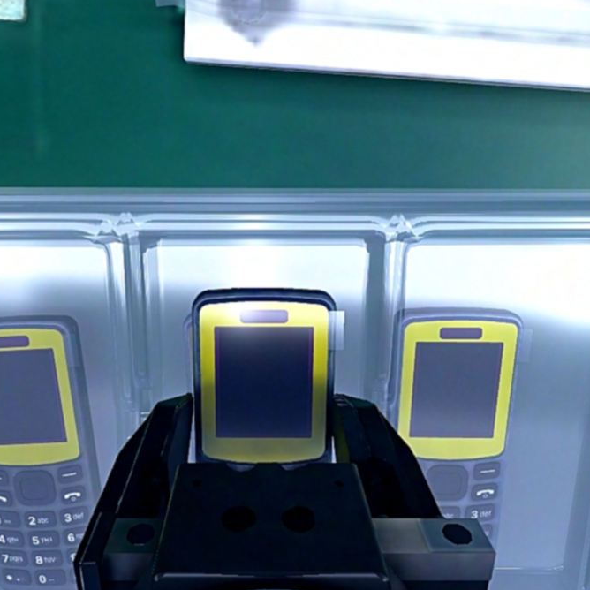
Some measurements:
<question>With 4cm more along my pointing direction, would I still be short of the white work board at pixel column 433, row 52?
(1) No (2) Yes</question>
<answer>1</answer>
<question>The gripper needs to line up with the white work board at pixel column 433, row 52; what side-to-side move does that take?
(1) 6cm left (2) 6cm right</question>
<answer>2</answer>
